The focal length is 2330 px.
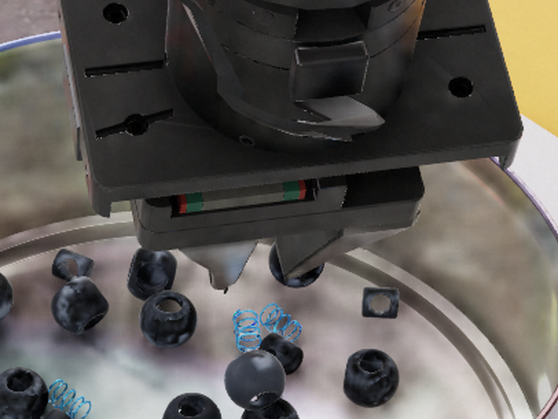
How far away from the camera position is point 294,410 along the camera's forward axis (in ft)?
1.938

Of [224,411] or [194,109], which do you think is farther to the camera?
[224,411]

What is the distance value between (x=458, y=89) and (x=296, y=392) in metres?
0.108

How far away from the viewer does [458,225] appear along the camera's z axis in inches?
24.33

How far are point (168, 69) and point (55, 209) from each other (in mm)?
127

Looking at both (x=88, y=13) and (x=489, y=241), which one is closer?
(x=88, y=13)

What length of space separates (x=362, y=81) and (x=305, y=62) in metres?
0.016

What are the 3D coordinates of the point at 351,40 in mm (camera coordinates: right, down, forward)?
(15, -36, 493)

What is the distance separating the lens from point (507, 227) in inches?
23.39

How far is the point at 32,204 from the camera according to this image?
0.650 metres

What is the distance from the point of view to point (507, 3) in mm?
764

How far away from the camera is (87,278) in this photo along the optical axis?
2.029ft

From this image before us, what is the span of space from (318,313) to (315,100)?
0.142m

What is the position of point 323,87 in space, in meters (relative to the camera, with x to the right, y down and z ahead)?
(0.010, -0.026, 0.498)

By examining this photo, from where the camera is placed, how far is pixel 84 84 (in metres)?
0.534

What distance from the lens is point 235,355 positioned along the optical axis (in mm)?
621

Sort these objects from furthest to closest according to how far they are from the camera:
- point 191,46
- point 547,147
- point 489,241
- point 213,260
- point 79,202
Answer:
1. point 547,147
2. point 79,202
3. point 489,241
4. point 213,260
5. point 191,46
